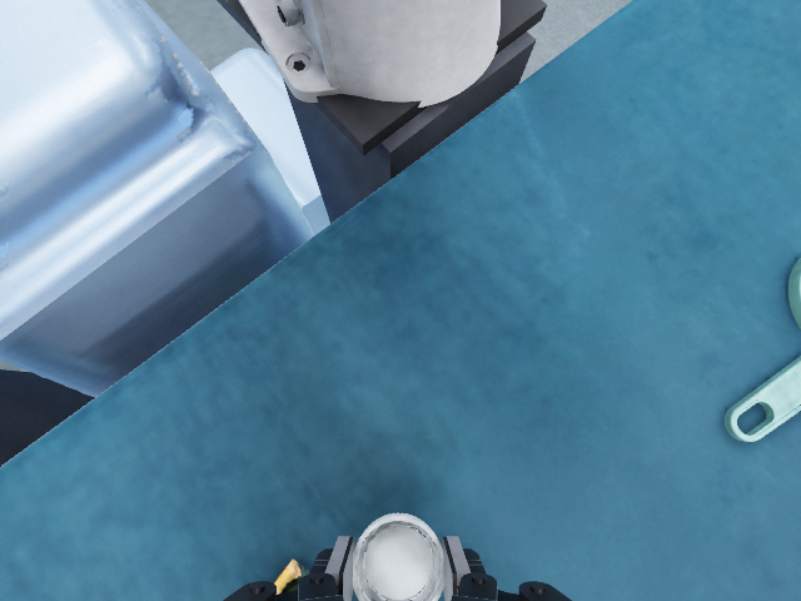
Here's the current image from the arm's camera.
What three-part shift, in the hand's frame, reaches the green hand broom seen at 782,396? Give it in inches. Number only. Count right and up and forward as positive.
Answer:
+8.8, +2.5, +2.6
